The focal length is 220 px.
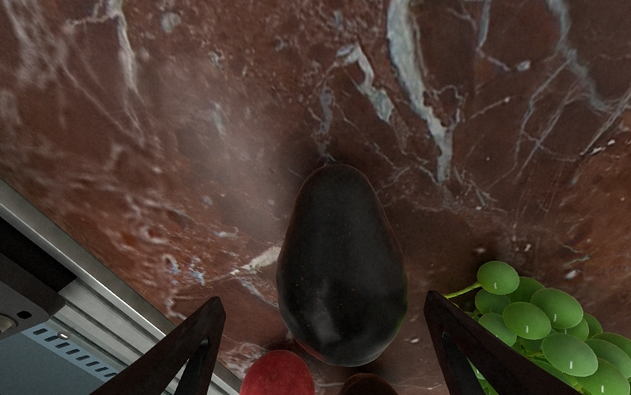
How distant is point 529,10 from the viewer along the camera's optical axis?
0.08 meters

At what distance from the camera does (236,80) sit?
100 millimetres

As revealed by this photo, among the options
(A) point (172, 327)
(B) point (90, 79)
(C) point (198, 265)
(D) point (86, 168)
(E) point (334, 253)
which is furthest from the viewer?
(A) point (172, 327)

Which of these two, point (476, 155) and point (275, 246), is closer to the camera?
point (476, 155)

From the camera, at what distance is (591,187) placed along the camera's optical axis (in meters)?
0.11

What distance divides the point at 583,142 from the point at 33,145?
279 mm

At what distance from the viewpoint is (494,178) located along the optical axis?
0.12 metres

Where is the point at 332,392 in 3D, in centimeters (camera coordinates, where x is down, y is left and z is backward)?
(19.9, -1.7, -22.7)

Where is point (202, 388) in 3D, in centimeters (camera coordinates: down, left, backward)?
(7.1, 4.2, -8.2)

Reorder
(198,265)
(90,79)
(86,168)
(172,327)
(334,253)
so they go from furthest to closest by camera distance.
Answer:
(172,327)
(198,265)
(86,168)
(90,79)
(334,253)

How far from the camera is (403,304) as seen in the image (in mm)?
87

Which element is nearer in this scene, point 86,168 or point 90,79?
point 90,79

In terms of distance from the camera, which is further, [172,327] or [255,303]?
[172,327]

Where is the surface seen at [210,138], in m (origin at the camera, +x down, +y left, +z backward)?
(-0.030, 0.053, -0.112)

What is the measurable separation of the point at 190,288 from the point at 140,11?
16.3 cm

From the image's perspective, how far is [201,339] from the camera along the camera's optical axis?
3.21 inches

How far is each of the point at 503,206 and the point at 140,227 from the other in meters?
0.22

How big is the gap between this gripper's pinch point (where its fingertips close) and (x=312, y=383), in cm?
12.4

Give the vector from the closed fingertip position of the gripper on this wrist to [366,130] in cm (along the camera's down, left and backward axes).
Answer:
(-7.9, -2.1, -0.9)

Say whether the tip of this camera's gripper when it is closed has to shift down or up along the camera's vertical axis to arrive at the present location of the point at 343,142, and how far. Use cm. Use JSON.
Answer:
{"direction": "up", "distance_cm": 7.4}

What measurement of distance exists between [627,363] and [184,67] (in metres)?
0.26

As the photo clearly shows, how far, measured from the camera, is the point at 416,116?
0.337ft

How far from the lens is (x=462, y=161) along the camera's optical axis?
0.11 meters

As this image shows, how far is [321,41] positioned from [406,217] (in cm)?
9.8

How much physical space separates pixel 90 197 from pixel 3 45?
7.5cm

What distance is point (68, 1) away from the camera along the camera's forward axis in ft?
0.29

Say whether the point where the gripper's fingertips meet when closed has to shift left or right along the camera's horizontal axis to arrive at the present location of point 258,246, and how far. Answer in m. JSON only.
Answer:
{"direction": "left", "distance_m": 0.040}
